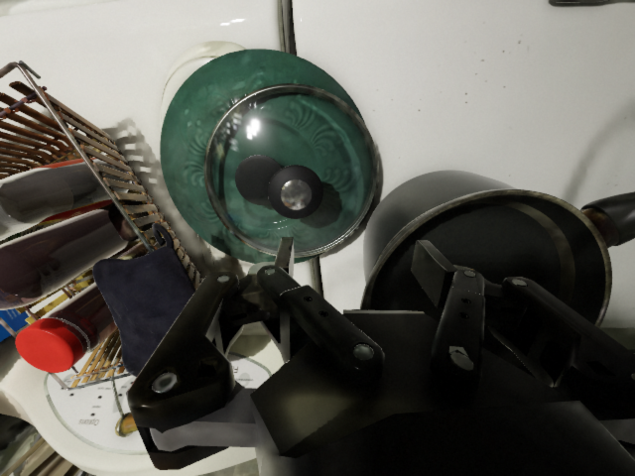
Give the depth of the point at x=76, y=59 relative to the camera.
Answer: It's about 30.2 cm away.
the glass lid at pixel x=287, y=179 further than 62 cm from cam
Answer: Nope
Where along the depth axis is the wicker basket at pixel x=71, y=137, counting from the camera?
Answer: Close to 24.1 cm.
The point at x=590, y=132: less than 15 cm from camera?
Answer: Nope
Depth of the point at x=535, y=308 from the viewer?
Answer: It's roughly 10.5 cm from the lens.
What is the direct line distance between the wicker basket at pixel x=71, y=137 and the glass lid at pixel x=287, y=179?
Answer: ~18.9 cm
